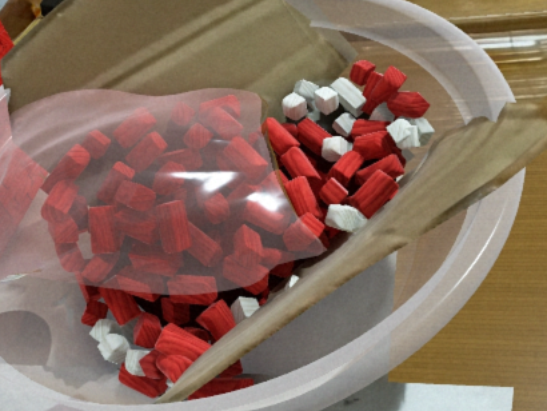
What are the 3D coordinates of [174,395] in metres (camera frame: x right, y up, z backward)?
(-0.022, -0.042, -0.120)

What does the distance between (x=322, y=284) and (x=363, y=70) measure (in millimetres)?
111

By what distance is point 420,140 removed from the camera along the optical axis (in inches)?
7.43

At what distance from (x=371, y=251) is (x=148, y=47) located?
13.2 cm

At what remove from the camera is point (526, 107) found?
14.1 centimetres

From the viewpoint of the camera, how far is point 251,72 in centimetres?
21.9

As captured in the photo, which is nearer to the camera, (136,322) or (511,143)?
(511,143)

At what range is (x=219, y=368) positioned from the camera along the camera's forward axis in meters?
0.12

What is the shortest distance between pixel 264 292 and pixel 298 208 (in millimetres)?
31

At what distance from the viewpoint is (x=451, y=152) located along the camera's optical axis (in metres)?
0.16

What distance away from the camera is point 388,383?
0.556 feet

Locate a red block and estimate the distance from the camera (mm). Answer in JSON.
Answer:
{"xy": [415, 108], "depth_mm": 186}

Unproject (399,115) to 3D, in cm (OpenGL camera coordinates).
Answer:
(4.6, 3.3, -19.5)

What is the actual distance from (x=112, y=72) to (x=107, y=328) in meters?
0.10

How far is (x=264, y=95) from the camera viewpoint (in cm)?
21.9

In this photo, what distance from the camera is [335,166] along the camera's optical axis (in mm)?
190

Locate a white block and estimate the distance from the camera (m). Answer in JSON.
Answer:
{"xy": [303, 88], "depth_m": 0.210}

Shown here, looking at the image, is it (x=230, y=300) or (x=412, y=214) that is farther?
(x=230, y=300)

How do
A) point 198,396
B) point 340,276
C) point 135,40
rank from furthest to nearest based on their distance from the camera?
point 135,40, point 198,396, point 340,276
